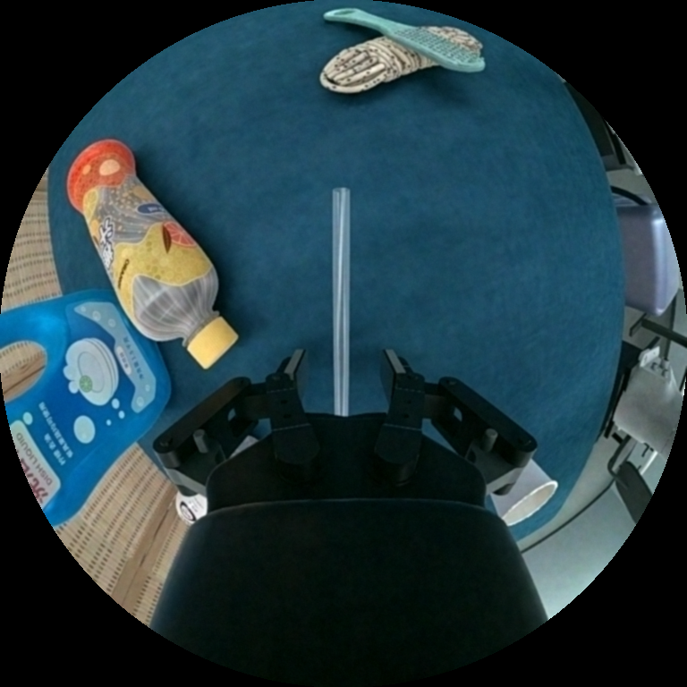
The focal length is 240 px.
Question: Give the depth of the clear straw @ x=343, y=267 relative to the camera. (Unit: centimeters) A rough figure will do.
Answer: 15 cm

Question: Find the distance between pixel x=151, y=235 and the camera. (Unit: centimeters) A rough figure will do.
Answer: 9 cm

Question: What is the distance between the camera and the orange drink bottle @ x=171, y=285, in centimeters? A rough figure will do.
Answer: 10 cm

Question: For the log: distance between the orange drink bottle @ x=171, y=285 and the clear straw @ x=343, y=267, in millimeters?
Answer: 103 mm

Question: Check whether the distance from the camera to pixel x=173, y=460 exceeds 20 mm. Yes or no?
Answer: yes

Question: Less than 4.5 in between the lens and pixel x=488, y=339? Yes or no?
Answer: no

